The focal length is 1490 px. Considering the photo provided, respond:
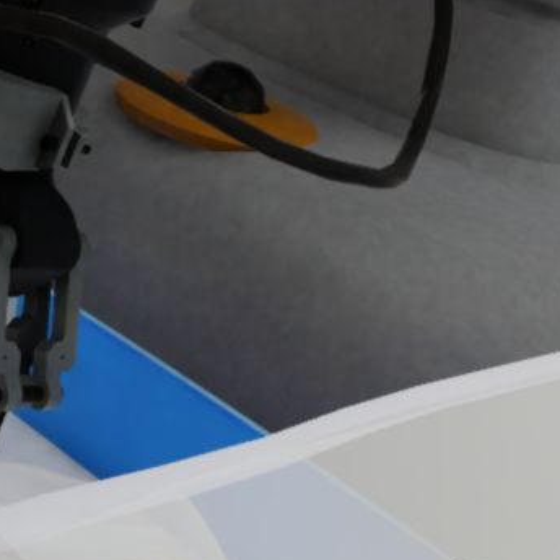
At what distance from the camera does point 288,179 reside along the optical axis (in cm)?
63.5

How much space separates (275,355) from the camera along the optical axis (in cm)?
60.9

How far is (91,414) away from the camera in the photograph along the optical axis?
587 millimetres

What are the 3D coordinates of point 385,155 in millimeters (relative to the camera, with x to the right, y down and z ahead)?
(48, -57, 689)

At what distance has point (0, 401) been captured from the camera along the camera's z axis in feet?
1.425

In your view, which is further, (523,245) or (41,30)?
(523,245)

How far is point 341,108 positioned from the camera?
734mm

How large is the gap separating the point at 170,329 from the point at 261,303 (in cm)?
4.5

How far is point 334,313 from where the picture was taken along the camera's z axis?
1.970 feet

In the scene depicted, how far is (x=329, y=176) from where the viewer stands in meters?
0.365

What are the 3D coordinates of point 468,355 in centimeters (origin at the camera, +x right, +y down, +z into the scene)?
(7.4, 3.0, 59.2)

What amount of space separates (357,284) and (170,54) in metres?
0.211

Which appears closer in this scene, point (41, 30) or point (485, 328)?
point (41, 30)

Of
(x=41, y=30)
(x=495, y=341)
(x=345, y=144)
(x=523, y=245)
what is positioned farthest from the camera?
(x=345, y=144)

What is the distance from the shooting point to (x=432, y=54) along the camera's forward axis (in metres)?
0.430

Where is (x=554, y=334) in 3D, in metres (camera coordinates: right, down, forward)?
(0.110, 0.022, 0.600)

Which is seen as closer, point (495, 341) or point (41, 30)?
point (41, 30)

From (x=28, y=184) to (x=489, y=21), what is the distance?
32.7 cm

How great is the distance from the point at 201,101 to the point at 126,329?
30.8 centimetres

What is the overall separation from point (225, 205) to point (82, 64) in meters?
0.190

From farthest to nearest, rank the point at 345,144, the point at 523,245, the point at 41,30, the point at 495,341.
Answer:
the point at 345,144 → the point at 523,245 → the point at 495,341 → the point at 41,30

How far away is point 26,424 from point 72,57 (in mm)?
220

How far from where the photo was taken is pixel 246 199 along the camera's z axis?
24.64 inches
